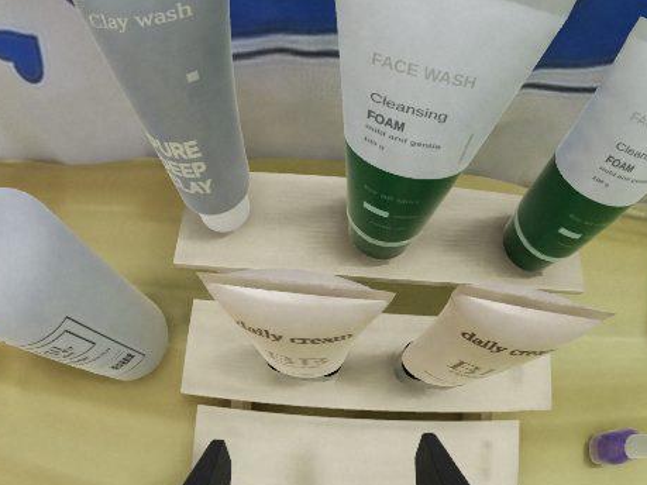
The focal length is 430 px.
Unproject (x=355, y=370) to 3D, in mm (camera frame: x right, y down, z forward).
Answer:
(16, 62, 204)

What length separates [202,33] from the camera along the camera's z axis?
0.092 meters

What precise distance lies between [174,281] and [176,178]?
6.99 inches

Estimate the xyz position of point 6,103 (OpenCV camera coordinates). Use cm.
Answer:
(-24.8, -11.4, 26.4)

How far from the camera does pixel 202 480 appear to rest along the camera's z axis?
0.086 meters

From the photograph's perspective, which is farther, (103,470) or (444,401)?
(103,470)

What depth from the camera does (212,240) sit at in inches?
7.39

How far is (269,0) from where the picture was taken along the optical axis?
7.64 inches

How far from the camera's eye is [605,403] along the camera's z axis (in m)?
0.268

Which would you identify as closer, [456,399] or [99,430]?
[456,399]

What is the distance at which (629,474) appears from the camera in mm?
244

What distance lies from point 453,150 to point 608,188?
0.056 metres

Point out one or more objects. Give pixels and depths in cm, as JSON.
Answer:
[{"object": "tall white bottle", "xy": [64, 322], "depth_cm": 16.1}, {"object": "beige cream tube", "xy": [281, 305], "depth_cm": 10.0}, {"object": "grey-blue cleanser tube", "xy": [128, 0], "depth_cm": 8.0}]

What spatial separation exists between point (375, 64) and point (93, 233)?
0.300m

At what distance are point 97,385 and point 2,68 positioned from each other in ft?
0.788

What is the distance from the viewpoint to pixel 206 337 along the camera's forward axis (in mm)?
208

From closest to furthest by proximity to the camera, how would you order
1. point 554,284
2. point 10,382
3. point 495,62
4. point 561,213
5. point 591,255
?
point 495,62, point 561,213, point 554,284, point 10,382, point 591,255

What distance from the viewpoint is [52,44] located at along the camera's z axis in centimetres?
22.6
